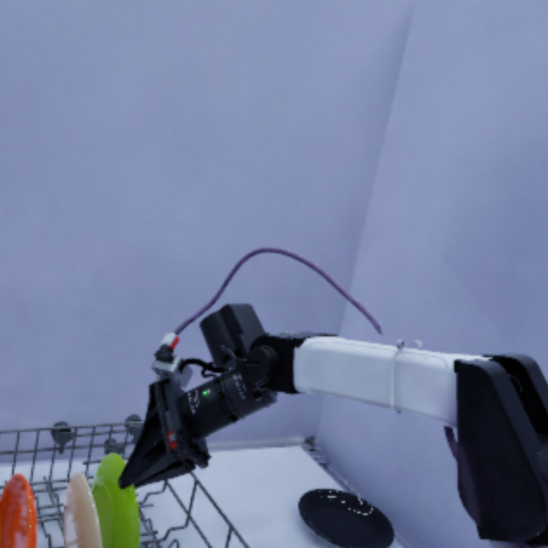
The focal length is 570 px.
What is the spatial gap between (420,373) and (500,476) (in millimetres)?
97

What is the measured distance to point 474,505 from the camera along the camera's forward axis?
463 mm

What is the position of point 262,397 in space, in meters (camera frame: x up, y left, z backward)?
(-0.139, 0.016, -0.665)

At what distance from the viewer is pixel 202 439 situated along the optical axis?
0.700m

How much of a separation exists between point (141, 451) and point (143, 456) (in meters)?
0.010

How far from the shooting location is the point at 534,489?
43.4 centimetres

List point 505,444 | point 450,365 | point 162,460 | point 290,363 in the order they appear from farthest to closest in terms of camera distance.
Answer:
point 162,460 > point 290,363 > point 450,365 > point 505,444

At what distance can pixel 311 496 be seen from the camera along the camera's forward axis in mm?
1006

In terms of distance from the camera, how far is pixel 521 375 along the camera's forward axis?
1.700ft

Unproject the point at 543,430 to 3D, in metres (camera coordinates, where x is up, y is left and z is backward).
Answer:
(-0.126, -0.216, -0.507)

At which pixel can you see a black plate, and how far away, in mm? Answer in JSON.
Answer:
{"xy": [351, 524], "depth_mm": 977}

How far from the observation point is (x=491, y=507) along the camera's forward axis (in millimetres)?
454

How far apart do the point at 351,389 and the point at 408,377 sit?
0.063 metres

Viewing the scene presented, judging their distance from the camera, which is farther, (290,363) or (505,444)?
(290,363)

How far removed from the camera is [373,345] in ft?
1.861

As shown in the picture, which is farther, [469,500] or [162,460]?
[162,460]

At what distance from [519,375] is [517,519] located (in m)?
0.122

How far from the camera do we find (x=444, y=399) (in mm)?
495
